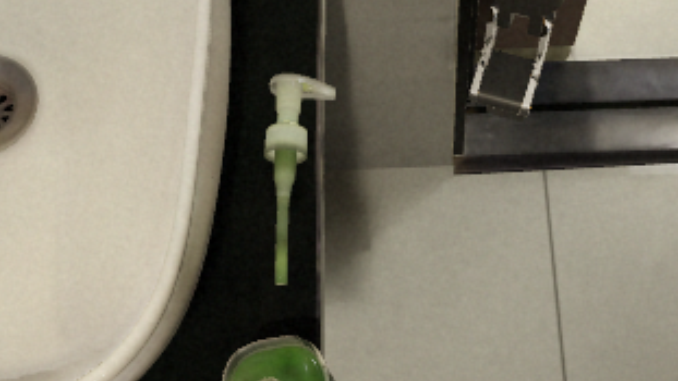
Q: In the actual world, the spot at (x=186, y=364) is how far from the spot at (x=216, y=179) in mm?
A: Roughly 120 millimetres
Q: Depth to the spot at (x=458, y=188), please. (Unit: mm)
A: Roughly 1357 millimetres
Q: Can you tell if the spot at (x=27, y=229) is more than 840 millimetres away from the camera?
A: No
Q: the spot at (x=373, y=323) further than 2000 millimetres from cam
A: No
Q: How far is the spot at (x=75, y=11) away from the spot at (x=458, y=188) in mm?
A: Roughly 835 millimetres
Q: Give me the range from the camera to the spot at (x=75, y=11). (Unit: mm)
A: Roughly 614 millimetres
